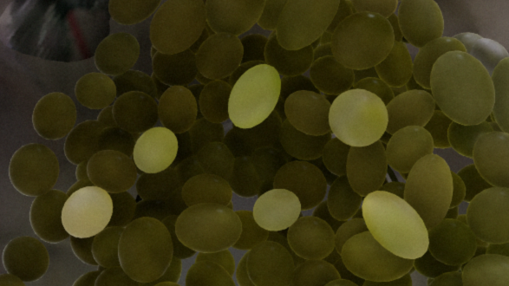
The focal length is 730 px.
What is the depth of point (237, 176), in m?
0.269
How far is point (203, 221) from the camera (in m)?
0.240
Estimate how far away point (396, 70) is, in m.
0.262
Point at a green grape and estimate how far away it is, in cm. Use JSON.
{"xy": [148, 151], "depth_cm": 25.1}
